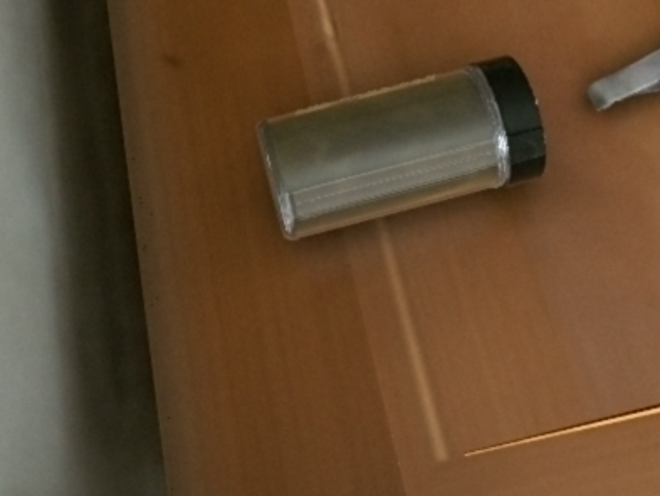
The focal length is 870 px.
What length does the spice jar near (387, 165) have, in centimeters? -> 7.8
Please work out how wide the spice jar near (387, 165) is. (Unit: centimeters) -> 4.1
Where along the depth axis is the spice jar near (387, 165), counting from the camera, in centimeters? -> 28.0
